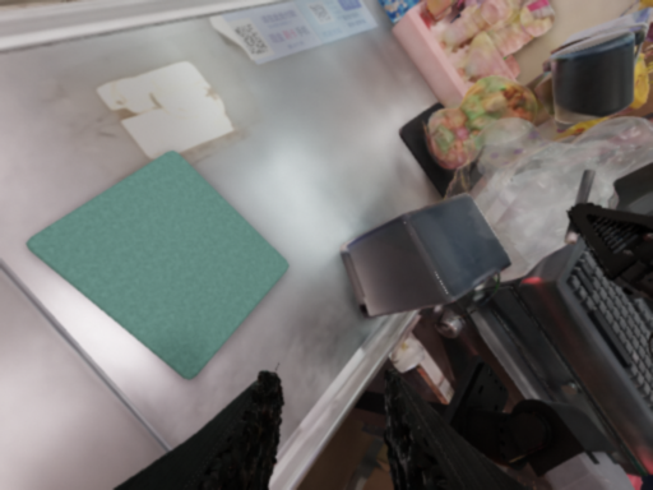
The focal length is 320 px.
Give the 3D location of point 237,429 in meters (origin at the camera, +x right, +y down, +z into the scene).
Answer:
(-0.017, 0.035, 0.061)

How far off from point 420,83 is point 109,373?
0.678 m

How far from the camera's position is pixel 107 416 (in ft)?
0.891

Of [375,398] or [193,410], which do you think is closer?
[193,410]

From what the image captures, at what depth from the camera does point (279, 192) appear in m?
0.412

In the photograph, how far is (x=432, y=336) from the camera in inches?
30.05

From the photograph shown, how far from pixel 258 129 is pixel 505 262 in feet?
1.135

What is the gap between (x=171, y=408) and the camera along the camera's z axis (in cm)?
29.2

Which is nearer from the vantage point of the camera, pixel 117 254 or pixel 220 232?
pixel 117 254

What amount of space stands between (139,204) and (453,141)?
0.450 m

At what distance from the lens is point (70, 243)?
0.929 feet

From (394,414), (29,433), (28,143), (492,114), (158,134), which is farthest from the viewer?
(492,114)

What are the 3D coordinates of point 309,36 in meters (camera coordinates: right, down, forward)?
(-0.028, -0.334, 0.519)

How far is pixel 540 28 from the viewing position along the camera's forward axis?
601mm

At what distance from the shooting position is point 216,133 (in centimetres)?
38.9

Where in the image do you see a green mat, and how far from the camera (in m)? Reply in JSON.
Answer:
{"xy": [170, 289], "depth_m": 0.313}

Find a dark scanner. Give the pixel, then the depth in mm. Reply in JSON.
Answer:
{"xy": [438, 246], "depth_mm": 334}

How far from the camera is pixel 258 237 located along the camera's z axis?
37.4 centimetres

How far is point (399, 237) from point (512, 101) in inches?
11.76
